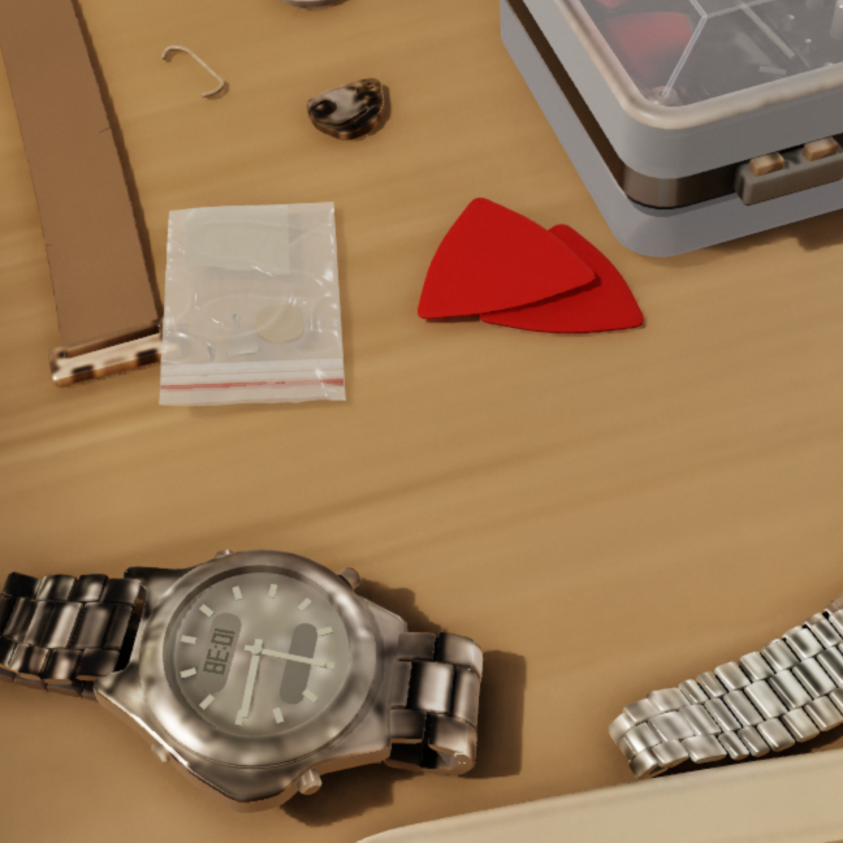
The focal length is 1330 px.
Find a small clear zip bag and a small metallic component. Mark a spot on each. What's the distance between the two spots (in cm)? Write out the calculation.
Small clear zip bag: at (250, 275), depth ≈ 30.7 cm
Small metallic component: at (324, 109), depth ≈ 34.4 cm
Gap in the image plane ≈ 4.8 cm
Depth gap = 34.4 - 30.7 = 3.7 cm
Distance = sqrt(gap in the image plane^2 + depth gap^2) = sqrt(4.8^2 + 3.7^2) = 6.1 cm
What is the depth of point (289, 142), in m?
0.34
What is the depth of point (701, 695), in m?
0.23
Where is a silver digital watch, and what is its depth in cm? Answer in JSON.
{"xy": [307, 678], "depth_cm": 22.7}
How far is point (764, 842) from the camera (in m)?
0.21
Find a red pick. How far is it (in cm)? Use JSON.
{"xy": [510, 255], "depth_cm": 30.2}
